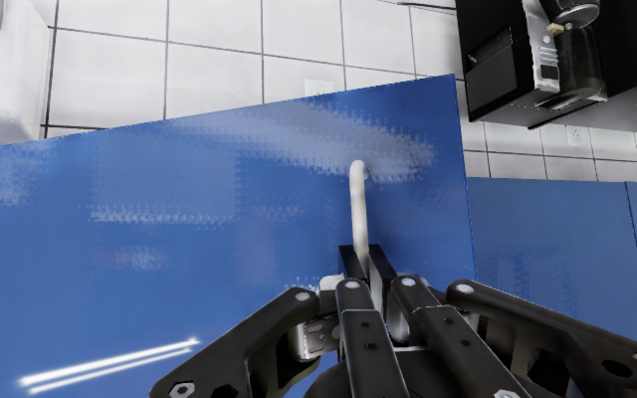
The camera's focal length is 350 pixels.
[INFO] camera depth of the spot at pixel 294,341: 117 mm.
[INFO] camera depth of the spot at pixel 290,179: 205 mm.
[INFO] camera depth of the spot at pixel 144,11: 742 mm.
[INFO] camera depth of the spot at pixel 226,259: 208 mm.
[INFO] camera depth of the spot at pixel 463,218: 177 mm.
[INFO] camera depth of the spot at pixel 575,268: 495 mm.
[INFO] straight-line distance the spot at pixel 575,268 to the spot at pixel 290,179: 490 mm.
